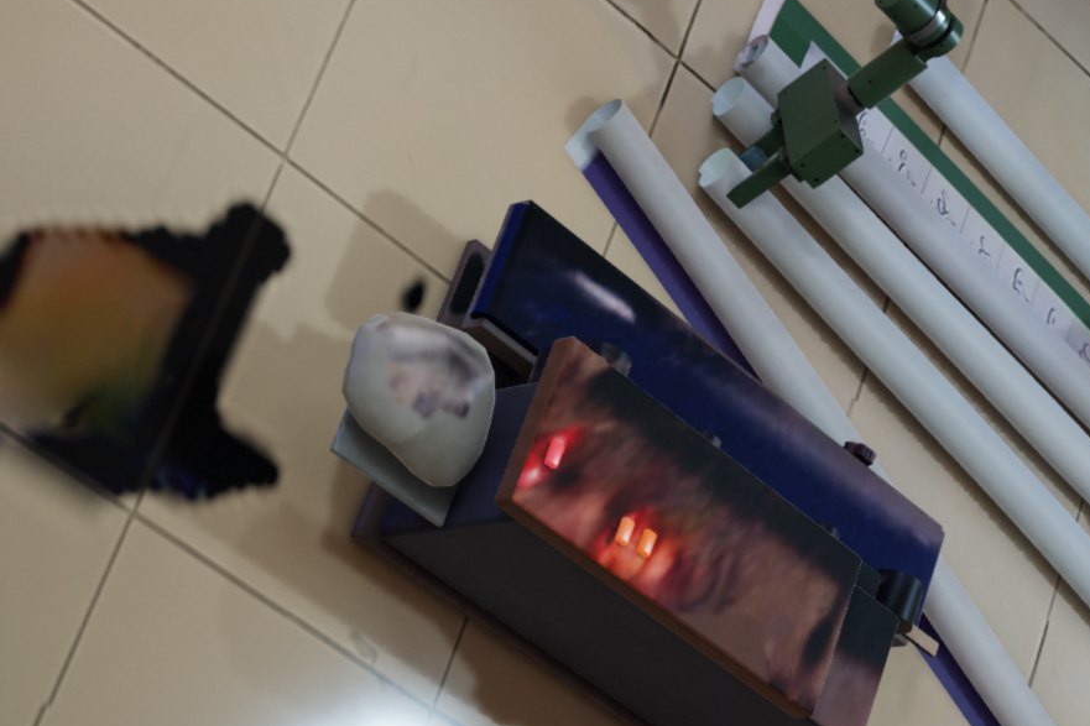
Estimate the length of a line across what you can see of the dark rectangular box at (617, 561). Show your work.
Actual size ≈ 38.4 cm
Opposite edges: (540, 667), (753, 377)
Apparent size = sqrt((753 - 540)^2 + (667 - 377)^2) = 360 px
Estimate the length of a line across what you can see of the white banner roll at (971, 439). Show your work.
Actual size ≈ 5.8 cm
Opposite edges: (953, 457), (988, 425)
Apparent size = sqrt((988 - 953)^2 + (457 - 425)^2) = 47 px
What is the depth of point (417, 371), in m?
3.049
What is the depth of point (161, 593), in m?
3.039
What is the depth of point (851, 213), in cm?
369.6
